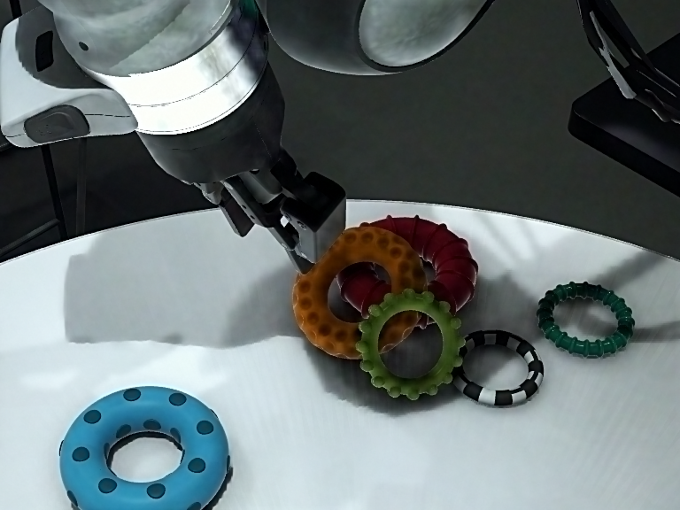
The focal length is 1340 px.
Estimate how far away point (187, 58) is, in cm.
58.8
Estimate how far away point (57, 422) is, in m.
0.810
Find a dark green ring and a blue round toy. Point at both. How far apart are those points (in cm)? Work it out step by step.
Dark green ring: pixel (614, 344), depth ≈ 85.8 cm
Blue round toy: pixel (89, 472), depth ≈ 74.9 cm
Difference in the image plane ≈ 32.1 cm
Depth difference = 85.8 - 74.9 = 10.9 cm
Straight-line distance = √(difference in the image plane² + depth difference²) = √(32.1² + 10.9²) = 33.9 cm
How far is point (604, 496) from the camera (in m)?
0.785
